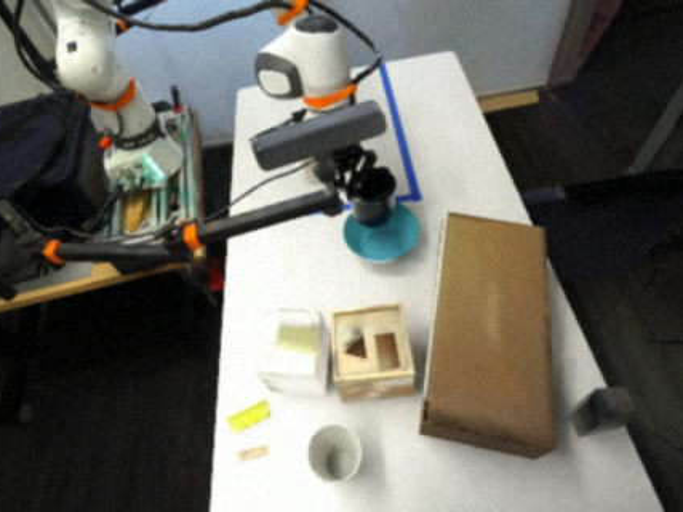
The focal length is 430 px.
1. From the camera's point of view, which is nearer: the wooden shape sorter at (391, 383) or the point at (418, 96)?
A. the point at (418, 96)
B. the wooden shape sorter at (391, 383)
B
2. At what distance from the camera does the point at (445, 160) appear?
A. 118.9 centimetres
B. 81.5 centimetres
A
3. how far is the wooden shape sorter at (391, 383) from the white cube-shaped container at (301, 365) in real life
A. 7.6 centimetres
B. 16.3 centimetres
B
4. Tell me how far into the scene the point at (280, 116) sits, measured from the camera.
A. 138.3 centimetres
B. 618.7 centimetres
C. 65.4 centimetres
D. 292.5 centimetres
A
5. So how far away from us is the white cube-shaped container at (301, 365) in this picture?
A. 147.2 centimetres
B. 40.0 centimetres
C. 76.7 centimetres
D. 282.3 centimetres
C
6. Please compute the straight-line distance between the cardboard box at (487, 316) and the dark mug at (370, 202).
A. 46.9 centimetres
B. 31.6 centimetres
B
